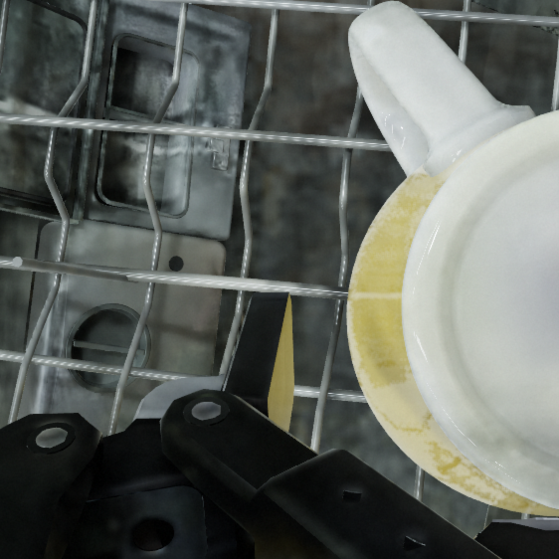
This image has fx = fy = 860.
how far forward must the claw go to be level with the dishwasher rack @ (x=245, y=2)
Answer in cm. 13.8 cm
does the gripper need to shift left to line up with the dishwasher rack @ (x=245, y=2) yes
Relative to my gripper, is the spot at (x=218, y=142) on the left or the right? left
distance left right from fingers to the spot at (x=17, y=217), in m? left by 0.161 m
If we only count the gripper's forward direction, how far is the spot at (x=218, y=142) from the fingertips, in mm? 216 mm
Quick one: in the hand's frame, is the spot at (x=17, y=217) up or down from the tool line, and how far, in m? down by 0.038 m
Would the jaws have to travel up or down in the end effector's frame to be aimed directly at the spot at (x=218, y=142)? down
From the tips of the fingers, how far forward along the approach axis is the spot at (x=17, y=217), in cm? 15.4 cm
